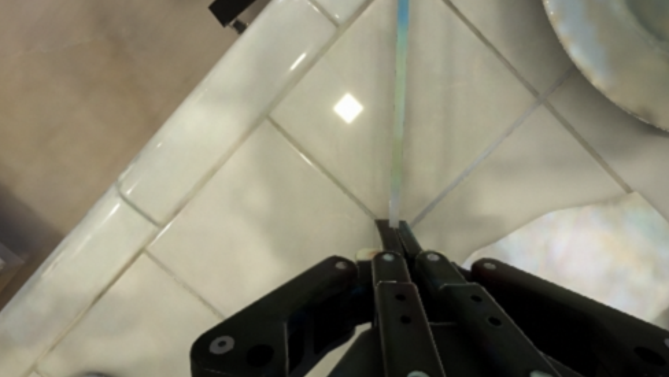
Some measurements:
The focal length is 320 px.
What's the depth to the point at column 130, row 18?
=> It's about 1.013 m away.
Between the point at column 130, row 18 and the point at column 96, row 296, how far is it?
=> Looks like 1.159 m.
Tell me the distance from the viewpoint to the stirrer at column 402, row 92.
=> Looks like 0.141 m.
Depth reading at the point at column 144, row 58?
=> I'd estimate 1.045 m.
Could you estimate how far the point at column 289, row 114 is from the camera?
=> Depth: 0.176 m.
